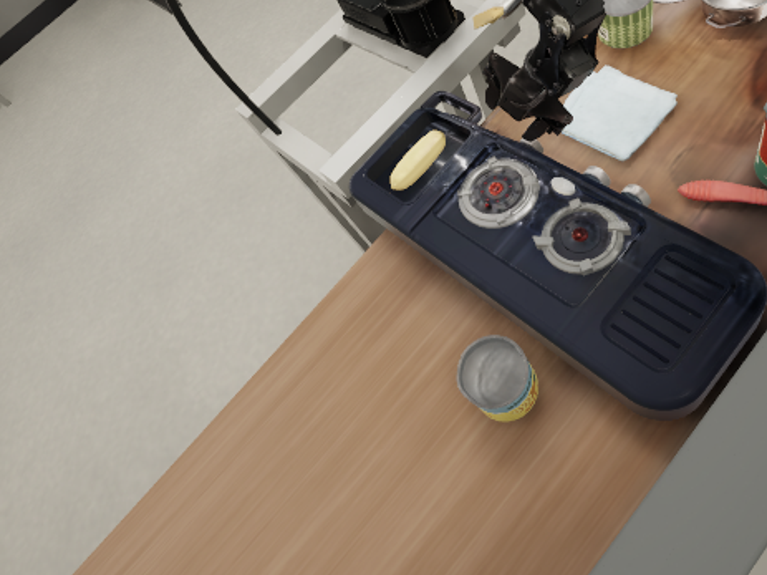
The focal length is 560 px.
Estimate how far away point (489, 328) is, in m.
0.564
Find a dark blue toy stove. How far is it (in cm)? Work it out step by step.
Pixel: (514, 199)
Edge pixels: (505, 318), (609, 178)
Size in pixels = √((609 − 505)² + (318 − 178)²) = 174 px
Actual size ≈ 18.2 cm
Depth = focal length × actual size / size in pixels = 560 × 18.2 / 174 = 58.6 cm
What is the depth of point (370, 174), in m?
0.683
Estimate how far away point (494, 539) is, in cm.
46.7
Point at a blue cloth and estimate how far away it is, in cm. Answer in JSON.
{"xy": [615, 128], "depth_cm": 62.7}
